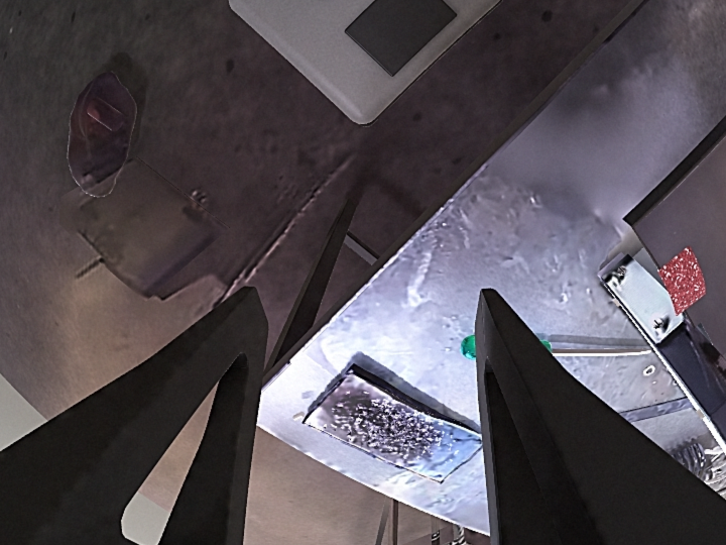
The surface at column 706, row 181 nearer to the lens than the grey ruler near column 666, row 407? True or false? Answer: True.
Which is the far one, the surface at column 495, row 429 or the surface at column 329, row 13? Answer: The surface at column 329, row 13.
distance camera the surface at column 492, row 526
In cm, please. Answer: 7.1cm.
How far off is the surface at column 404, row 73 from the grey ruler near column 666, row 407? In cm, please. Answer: 79.4cm.
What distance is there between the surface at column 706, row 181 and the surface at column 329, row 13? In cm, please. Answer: 82.8cm.
